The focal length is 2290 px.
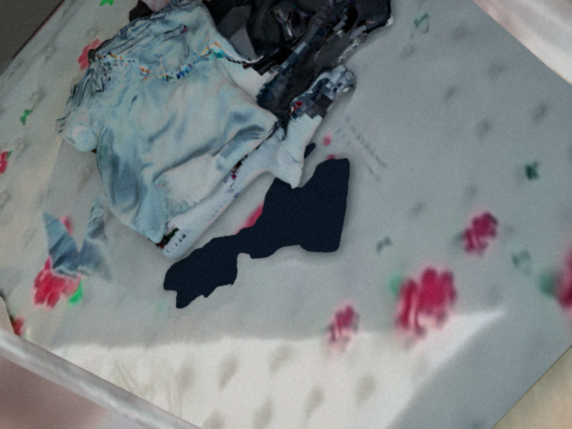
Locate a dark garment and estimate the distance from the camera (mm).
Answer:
(293, 218), 3997 mm

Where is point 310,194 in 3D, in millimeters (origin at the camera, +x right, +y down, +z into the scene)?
(43, -35, 3994)

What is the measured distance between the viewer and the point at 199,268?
13.451 feet

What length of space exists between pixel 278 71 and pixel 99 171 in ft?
1.359

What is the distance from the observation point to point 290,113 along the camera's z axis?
4050 mm

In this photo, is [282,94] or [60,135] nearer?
[282,94]

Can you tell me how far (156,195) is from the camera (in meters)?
4.150

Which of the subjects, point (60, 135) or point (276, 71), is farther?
point (60, 135)

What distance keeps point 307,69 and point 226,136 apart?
19.1 centimetres

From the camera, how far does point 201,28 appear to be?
418.6 cm

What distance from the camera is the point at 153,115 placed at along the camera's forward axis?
422.2 cm

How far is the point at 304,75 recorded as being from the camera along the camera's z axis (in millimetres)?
4104

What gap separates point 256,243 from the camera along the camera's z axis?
4032 mm

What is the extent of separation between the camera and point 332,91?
4.046 meters

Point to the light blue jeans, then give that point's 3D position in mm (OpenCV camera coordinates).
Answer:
[167,121], at (-217, -171, 4189)

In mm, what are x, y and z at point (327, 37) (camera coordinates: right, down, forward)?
(75, -319, 4116)

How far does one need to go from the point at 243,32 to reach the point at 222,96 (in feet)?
0.392

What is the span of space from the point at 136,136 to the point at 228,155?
0.255 meters
